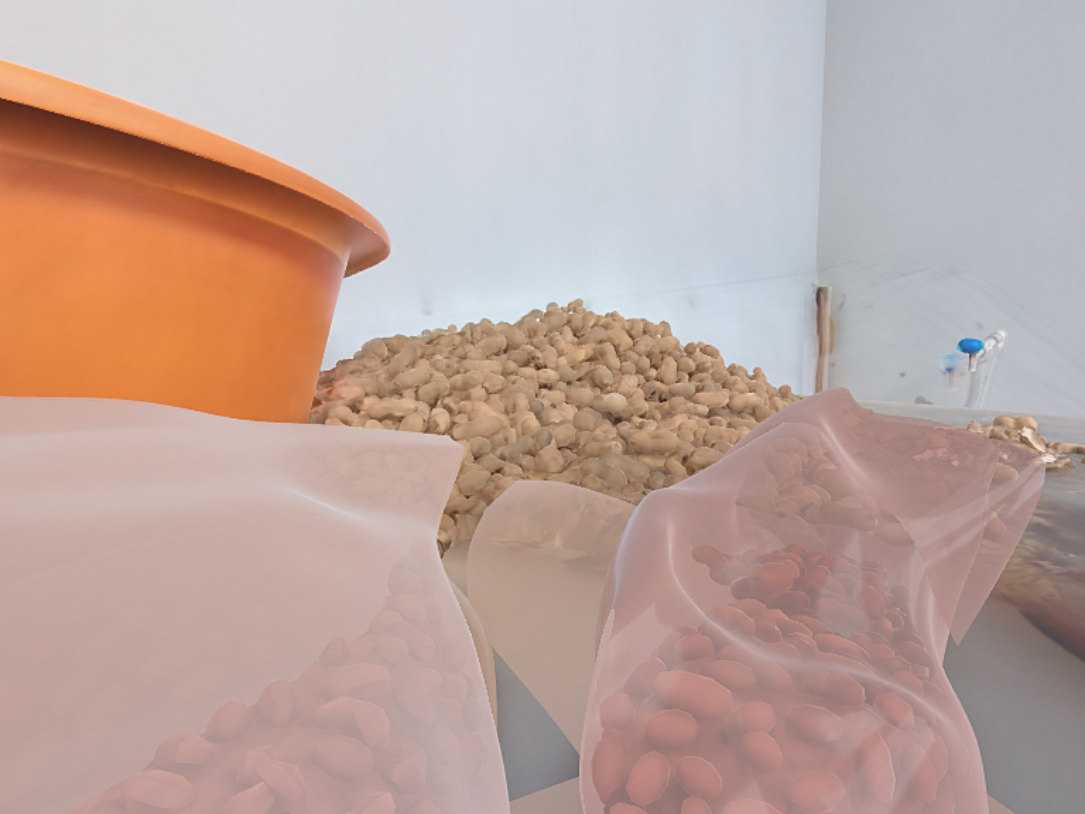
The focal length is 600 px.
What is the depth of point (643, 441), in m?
0.402
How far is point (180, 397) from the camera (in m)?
0.287
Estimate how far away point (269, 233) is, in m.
0.313
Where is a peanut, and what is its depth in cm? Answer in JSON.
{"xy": [647, 444], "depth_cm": 40.1}
